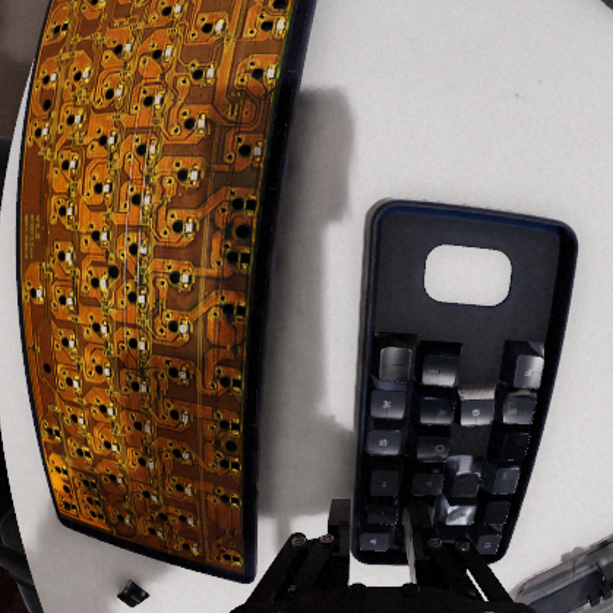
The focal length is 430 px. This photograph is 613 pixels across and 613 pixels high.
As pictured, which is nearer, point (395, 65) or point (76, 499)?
point (395, 65)

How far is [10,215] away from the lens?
0.595 feet

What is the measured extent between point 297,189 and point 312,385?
8.1 cm

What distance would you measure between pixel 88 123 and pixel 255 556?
0.206m

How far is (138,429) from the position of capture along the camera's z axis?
17.6 centimetres

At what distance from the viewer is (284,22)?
0.130 meters

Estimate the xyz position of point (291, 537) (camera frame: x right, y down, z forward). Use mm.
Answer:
(-7, 80, 136)

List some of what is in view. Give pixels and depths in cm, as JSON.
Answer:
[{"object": "orange keyboard circuit board", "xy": [47, 324], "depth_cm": 17.3}, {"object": "keycap", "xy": [465, 467], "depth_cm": 16.9}, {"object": "black phone case", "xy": [404, 312], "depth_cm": 16.6}]

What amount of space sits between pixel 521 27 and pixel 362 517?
0.232 metres

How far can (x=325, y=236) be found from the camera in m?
0.166

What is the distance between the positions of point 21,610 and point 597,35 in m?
1.569

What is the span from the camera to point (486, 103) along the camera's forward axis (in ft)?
0.480

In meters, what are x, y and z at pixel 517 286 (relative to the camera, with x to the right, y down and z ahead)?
(0.083, -0.010, 0.157)

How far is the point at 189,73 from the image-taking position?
14.0cm

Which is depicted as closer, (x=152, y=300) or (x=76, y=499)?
(x=152, y=300)

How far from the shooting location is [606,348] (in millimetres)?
159

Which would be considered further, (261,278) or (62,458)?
(62,458)

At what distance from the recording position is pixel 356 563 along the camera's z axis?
19.9 centimetres
